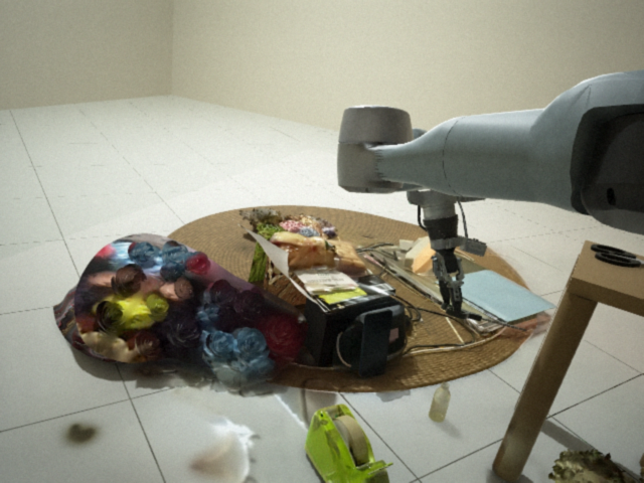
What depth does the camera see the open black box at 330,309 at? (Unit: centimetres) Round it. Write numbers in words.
One hundred twenty-five centimetres.
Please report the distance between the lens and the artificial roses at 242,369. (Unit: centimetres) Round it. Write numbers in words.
One hundred twenty-one centimetres.
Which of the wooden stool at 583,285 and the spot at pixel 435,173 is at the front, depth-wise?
The spot at pixel 435,173.
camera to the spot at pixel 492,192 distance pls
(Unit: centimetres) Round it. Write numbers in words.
Fifty-two centimetres.
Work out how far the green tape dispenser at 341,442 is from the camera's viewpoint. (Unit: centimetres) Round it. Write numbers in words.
Ninety-four centimetres.
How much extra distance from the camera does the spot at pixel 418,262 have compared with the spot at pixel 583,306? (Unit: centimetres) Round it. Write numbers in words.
Ninety-two centimetres.
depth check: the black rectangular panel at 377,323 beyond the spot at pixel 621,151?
Yes.
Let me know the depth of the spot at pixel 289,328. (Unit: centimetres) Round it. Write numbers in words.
One hundred twenty-eight centimetres.
